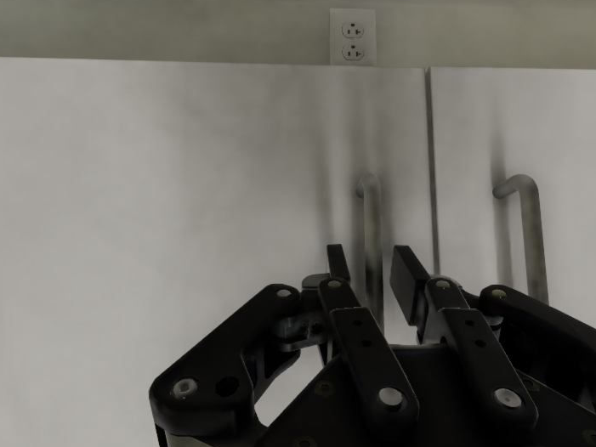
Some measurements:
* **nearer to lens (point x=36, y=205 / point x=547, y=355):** Point x=547, y=355
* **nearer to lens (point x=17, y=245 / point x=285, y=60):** Point x=17, y=245
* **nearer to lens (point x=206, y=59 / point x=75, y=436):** Point x=75, y=436
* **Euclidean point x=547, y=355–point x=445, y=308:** 4 centimetres
